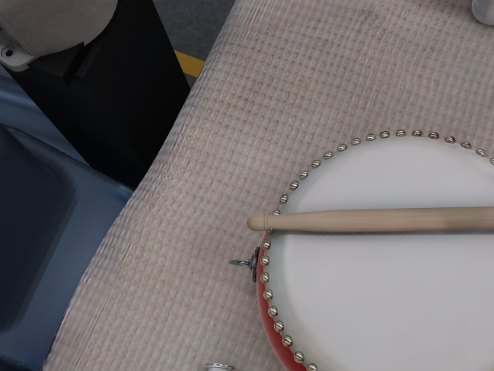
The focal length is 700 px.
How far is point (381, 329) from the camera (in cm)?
50.1
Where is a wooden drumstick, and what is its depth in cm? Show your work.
Pixel: (300, 222)
Opposite edges: (402, 207), (403, 230)
Size in the image = sqrt((403 - 402)**2 + (230 - 207)**2) = 23 px
Physical size ~ 1.7 cm
Depth = focal length * physical size / size in the image = 700 * 1.7 / 23 = 51.7 cm
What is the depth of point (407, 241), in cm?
52.0
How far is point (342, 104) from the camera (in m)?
0.708
